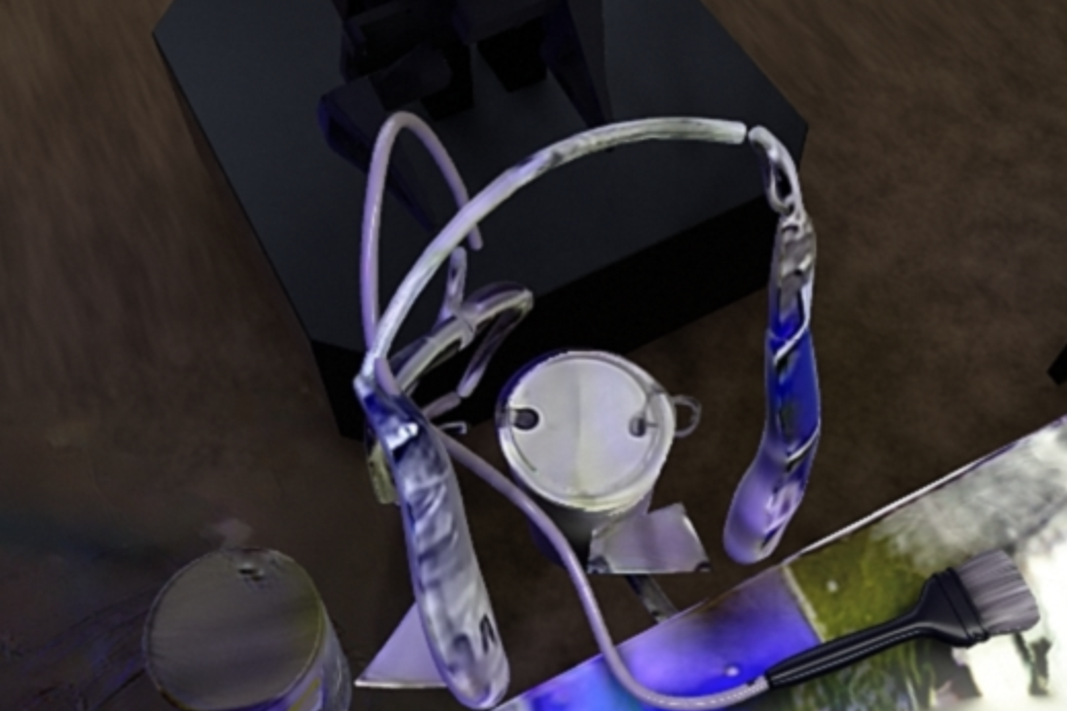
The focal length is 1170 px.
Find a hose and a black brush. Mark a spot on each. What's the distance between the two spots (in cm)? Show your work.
Hose: pixel (621, 134), depth ~ 37.9 cm
Black brush: pixel (1002, 594), depth ~ 51.4 cm
Offset across the image ~ 25.0 cm
Depth offset = 51.4 - 37.9 = 13.5 cm
Distance = sqrt(offset across the image**2 + depth offset**2) = sqrt(25.0**2 + 13.5**2) = 28.4 cm
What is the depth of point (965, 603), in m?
0.512
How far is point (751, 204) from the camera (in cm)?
127.1
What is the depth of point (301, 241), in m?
1.212
